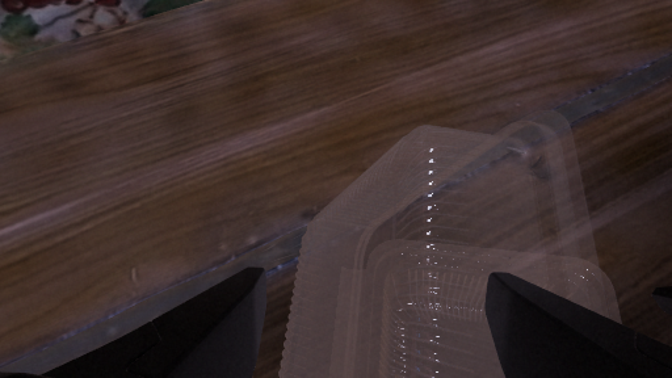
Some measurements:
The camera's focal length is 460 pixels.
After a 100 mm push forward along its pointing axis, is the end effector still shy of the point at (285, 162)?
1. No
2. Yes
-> 2
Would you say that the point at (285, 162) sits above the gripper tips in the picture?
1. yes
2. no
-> 1
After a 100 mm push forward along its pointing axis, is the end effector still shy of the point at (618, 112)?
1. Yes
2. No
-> 1
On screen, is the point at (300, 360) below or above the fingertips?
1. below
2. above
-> 1
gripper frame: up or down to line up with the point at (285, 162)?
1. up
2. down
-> 2
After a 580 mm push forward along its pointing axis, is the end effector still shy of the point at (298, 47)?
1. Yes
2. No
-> 2
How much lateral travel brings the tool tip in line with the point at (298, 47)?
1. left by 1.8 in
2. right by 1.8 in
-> 1
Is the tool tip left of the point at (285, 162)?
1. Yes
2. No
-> 2
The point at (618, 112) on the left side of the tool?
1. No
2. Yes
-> 1
